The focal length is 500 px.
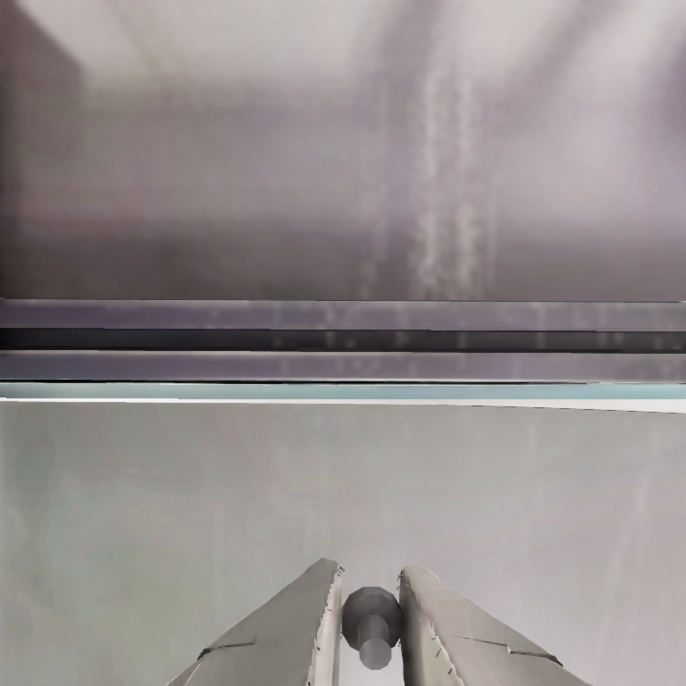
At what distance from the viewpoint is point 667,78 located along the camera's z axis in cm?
13.7

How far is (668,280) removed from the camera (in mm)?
140

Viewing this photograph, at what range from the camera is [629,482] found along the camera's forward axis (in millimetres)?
143

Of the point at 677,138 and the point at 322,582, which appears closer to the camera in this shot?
the point at 322,582

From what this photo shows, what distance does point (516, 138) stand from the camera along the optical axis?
0.138 meters

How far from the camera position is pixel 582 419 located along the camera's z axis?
0.465ft

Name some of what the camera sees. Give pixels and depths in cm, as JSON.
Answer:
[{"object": "grey peg", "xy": [362, 626], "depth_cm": 6.4}]

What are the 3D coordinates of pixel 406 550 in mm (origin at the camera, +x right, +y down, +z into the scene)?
(18, 60, 145)

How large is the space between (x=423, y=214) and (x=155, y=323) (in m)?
0.077

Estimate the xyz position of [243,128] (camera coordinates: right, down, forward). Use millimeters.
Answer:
(-28, -59, 138)

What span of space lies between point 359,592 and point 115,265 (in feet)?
0.373

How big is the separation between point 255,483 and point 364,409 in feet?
0.124

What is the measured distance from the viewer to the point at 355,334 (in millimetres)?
128

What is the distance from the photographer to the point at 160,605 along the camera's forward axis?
0.146m

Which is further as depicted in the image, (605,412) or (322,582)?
(605,412)

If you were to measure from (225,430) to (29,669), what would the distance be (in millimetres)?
93

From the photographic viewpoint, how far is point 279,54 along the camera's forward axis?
0.450ft

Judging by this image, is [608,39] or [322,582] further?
[608,39]
